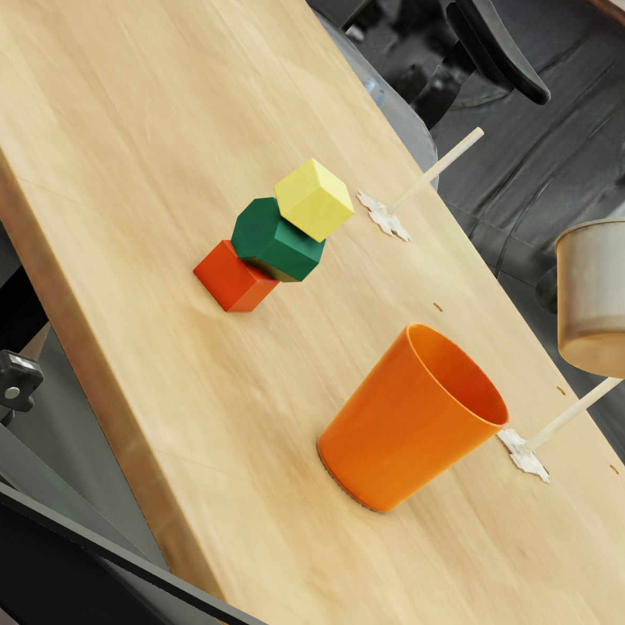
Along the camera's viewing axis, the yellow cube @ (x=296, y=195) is 1.13 m out.
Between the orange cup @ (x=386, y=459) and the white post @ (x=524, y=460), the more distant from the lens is the white post.
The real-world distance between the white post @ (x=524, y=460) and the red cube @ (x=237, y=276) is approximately 0.28 m.
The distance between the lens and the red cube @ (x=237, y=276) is 1.15 m.
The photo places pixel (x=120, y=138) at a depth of 1.24 m.
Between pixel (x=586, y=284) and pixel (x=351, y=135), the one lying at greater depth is pixel (x=351, y=135).
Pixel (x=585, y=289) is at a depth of 1.01 m.
